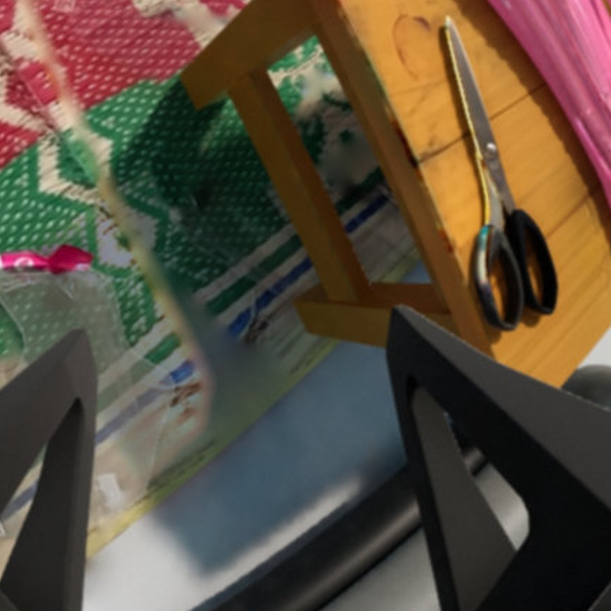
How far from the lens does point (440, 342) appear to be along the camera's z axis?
0.099m

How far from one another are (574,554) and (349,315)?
38.9 centimetres

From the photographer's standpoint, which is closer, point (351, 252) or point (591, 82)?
point (591, 82)

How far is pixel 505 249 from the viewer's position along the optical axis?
0.914 feet

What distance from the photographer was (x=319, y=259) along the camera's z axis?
450mm

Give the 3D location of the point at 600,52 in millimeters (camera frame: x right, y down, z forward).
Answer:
(170, -132, 278)

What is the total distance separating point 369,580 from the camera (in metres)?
0.423

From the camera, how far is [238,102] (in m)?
0.416

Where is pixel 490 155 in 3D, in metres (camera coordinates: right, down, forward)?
(0.093, -0.071, 0.275)

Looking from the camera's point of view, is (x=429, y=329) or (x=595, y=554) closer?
(x=595, y=554)

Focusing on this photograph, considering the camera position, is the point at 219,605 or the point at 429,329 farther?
the point at 219,605

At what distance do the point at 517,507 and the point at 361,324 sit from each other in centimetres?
19.6

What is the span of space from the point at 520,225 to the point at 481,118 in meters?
0.057

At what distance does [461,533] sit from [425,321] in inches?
1.59

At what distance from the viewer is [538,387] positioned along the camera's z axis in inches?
3.13

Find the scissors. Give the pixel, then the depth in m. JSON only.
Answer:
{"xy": [515, 282], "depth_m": 0.285}

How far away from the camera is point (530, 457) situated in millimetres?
68

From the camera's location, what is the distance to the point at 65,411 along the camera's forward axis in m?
0.095
